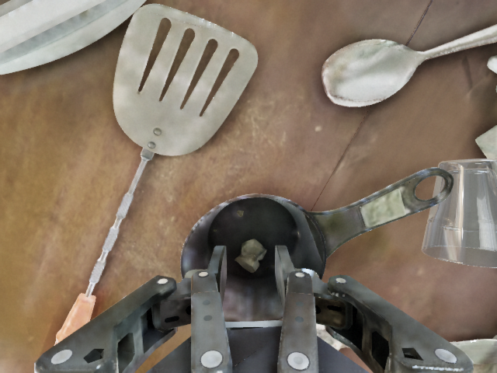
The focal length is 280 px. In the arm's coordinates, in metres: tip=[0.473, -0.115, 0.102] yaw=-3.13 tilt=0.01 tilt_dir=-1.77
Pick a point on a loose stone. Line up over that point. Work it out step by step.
Loose stone: pixel (254, 248)
Going straight down, the gripper lands at: (251, 251)
Error right in the image ≈ 0.002 m
Error up in the image ≈ 0.002 m
Image right, in the arm's axes = (cos(yaw), sin(yaw)) = (cos(-3.13), sin(-3.13)) = (-1.000, -0.012)
Image up, in the arm's axes = (-sin(yaw), cos(yaw)) = (0.012, -1.000)
Move = error right × image right + error up × image up = 0.002 × (-1.000, -0.012) + 0.002 × (0.012, -1.000) = (-0.002, -0.002) m
Goal = tip + move = (0.473, -0.115) + (-0.002, -0.002) = (0.471, -0.117) m
Length of the move = √((-0.002)² + (-0.002)²) = 0.003 m
Already lined up (within 0.02 m)? 0.003 < 0.02, so yes
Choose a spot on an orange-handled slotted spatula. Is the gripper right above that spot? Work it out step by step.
Orange-handled slotted spatula: pixel (138, 112)
Going straight down, the gripper lands at: (251, 251)
Error right in the image ≈ -0.071 m
Error up in the image ≈ 0.094 m
Image right, in the arm's axes = (cos(yaw), sin(yaw)) = (cos(-3.13), sin(-3.13)) = (-1.000, -0.012)
Image up, in the arm's axes = (-sin(yaw), cos(yaw)) = (0.012, -1.000)
Move = error right × image right + error up × image up = -0.071 × (-1.000, -0.012) + 0.094 × (0.012, -1.000) = (0.072, -0.093) m
Goal = tip + move = (0.473, -0.115) + (0.072, -0.093) = (0.545, -0.208) m
Length of the move = √(0.072² + (-0.093)²) = 0.118 m
Lined up (within 0.02 m)? 0.118 ≥ 0.02, so no
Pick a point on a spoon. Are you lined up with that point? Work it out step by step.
Spoon: pixel (363, 72)
Going straight down, the gripper lands at: (251, 251)
Error right in the image ≈ 0.072 m
Error up in the image ≈ 0.120 m
Image right, in the arm's axes = (cos(yaw), sin(yaw)) = (cos(-3.13), sin(-3.13)) = (-1.000, -0.012)
Image up, in the arm's axes = (-sin(yaw), cos(yaw)) = (0.012, -1.000)
Move = error right × image right + error up × image up = 0.072 × (-1.000, -0.012) + 0.120 × (0.012, -1.000) = (-0.071, -0.121) m
Goal = tip + move = (0.473, -0.115) + (-0.071, -0.121) = (0.402, -0.236) m
Length of the move = √((-0.071)² + (-0.121)²) = 0.140 m
Lined up (within 0.02 m)? 0.140 ≥ 0.02, so no
